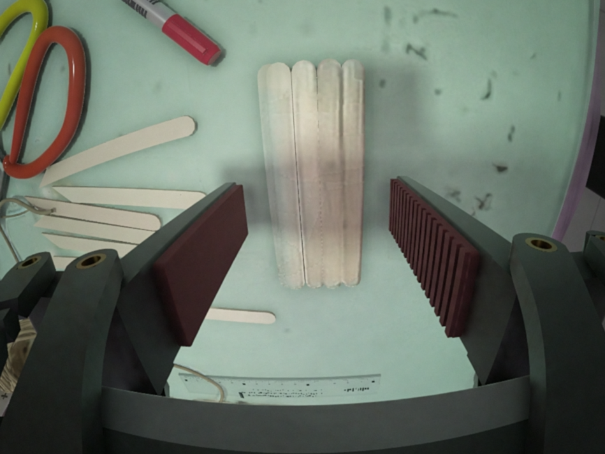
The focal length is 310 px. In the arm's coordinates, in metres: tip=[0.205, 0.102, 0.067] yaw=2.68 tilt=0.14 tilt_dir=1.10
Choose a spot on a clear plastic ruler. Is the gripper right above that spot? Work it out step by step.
Clear plastic ruler: at (244, 388)
Going straight down, the gripper lands at: (317, 189)
Offset right in the image: about -0.066 m
Offset up in the image: about -0.160 m
Image right, in the arm's axes = (cos(yaw), sin(yaw)) = (cos(2.68), sin(2.68)) = (-0.895, 0.445)
Image up, in the arm's axes = (-sin(yaw), cos(yaw)) = (-0.445, -0.895)
Move = offset right * image right + offset up * image up = -0.066 * (-0.895, 0.445) + (-0.160) * (-0.445, -0.895) = (0.130, 0.114) m
Goal = tip + move = (0.205, 0.102) + (0.130, 0.114) = (0.335, 0.216) m
Length of the move = sqrt(0.130^2 + 0.114^2) = 0.173 m
Lined up (within 0.02 m)? 0.173 >= 0.02, so no
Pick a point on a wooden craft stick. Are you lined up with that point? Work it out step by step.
Wooden craft stick: at (100, 197)
Going straight down, the gripper lands at: (317, 189)
Offset right in the image: about -0.119 m
Offset up in the image: about 0.005 m (measured in the arm's xy plane; from this camera angle, the point appears below the landing spot)
Image right, in the arm's axes = (cos(yaw), sin(yaw)) = (cos(2.68), sin(2.68)) = (-0.895, 0.445)
Image up, in the arm's axes = (-sin(yaw), cos(yaw)) = (-0.445, -0.895)
Move = offset right * image right + offset up * image up = -0.119 * (-0.895, 0.445) + 0.005 * (-0.445, -0.895) = (0.104, -0.057) m
Goal = tip + move = (0.205, 0.102) + (0.104, -0.057) = (0.309, 0.045) m
Length of the move = sqrt(0.104^2 + (-0.057)^2) = 0.119 m
Lined up (within 0.02 m)? 0.119 >= 0.02, so no
